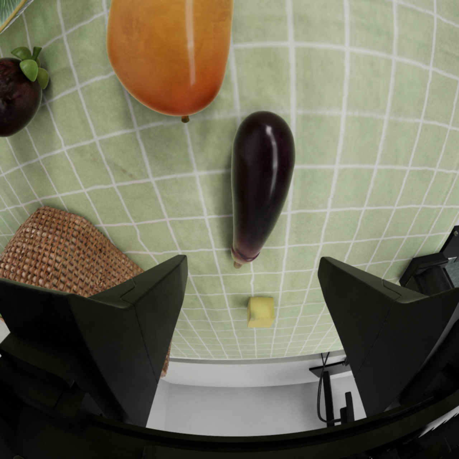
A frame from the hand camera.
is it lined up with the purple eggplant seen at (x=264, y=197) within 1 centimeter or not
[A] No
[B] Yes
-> A
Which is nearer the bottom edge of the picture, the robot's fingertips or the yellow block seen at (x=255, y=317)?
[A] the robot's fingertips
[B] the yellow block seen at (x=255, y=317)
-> B
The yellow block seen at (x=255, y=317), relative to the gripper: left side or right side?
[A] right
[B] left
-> A
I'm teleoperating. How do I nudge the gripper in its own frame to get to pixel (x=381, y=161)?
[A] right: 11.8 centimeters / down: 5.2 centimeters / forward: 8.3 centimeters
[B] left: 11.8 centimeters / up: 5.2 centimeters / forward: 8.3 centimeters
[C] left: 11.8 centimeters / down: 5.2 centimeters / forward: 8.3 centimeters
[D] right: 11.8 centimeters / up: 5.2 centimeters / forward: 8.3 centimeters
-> D
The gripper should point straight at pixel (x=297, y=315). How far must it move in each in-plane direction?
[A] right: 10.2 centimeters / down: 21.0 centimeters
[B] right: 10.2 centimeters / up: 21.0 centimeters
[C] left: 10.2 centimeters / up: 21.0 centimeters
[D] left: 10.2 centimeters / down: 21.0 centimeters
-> A
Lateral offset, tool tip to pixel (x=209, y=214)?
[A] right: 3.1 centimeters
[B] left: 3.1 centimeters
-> B
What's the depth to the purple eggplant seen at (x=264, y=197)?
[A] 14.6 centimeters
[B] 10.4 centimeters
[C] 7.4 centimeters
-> A
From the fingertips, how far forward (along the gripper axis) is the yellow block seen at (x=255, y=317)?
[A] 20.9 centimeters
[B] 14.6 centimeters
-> B
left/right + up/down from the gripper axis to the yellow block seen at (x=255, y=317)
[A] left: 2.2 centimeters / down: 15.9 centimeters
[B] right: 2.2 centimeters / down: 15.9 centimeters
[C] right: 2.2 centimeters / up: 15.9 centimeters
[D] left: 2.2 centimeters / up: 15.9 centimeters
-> B
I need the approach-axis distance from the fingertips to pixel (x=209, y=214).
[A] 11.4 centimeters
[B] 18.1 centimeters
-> A
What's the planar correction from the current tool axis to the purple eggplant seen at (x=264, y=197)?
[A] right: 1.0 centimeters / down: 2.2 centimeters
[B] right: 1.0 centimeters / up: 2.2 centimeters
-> B
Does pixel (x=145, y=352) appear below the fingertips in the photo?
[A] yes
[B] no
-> A
